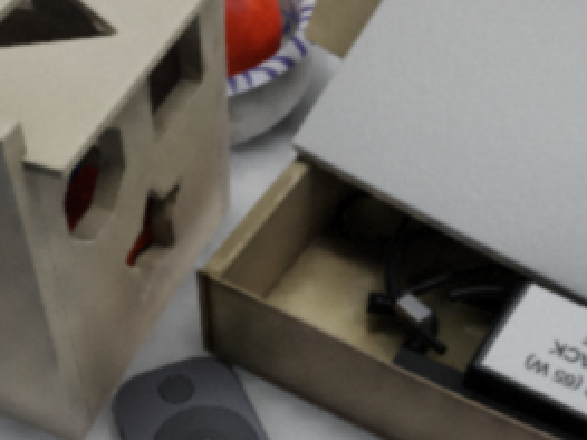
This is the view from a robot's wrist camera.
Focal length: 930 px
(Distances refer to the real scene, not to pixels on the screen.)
Based on this photo, what's the distance between the spot at pixel (x=3, y=266) and the spot at pixel (x=54, y=204)?
25 millimeters
Estimate, in the real 3D scene, the distance from the spot at pixel (x=380, y=18) to the spot at pixel (x=476, y=222).
90 millimeters
Is the spot at pixel (x=476, y=222) more distant from the camera than 270 millimeters? Answer yes or no.
yes
What's the distance from my viewpoint to the spot at pixel (x=54, y=204)?
268 millimeters
Measure the spot at pixel (x=463, y=405) to the spot at pixel (x=393, y=320), straight line.
79 millimeters
camera distance: the spot at pixel (x=463, y=405) less than the spot at pixel (x=393, y=320)? Answer yes or no.
yes
From the camera, how far is the spot at pixel (x=380, y=18)?
382 millimeters
Where along the depth axis is the spot at pixel (x=451, y=152), counting from the camera?
361 millimeters
